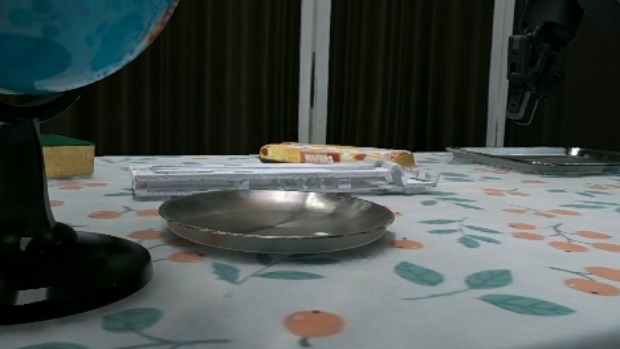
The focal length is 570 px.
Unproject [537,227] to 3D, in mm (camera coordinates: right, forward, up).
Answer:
(155, 395, -36)

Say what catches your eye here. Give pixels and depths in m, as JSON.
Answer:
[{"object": "white slotted holder", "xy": [345, 182], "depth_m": 0.490}, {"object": "silver metal plate", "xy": [329, 218], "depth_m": 0.380}, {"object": "silver metal tray", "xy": [558, 161], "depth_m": 0.835}]

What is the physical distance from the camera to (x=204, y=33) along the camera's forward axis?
3.046 ft

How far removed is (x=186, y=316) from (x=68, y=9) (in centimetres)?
11.7

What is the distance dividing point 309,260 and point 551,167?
48.8 cm

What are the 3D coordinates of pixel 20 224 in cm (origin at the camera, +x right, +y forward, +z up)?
(-12.0, 22.9, -2.1)

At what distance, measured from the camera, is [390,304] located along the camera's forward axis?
9.24 inches

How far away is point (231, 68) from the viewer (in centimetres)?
94.4

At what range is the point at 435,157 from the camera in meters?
0.858

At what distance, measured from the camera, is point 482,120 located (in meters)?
1.343

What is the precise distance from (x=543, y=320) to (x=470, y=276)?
5.4cm

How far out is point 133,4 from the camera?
20.3 centimetres

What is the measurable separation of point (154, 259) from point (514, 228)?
0.787ft

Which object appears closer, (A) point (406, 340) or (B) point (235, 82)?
(A) point (406, 340)

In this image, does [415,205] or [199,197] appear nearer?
[199,197]

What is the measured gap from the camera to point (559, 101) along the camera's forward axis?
4.336ft

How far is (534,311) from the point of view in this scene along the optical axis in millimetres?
235

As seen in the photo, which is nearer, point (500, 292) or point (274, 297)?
point (274, 297)
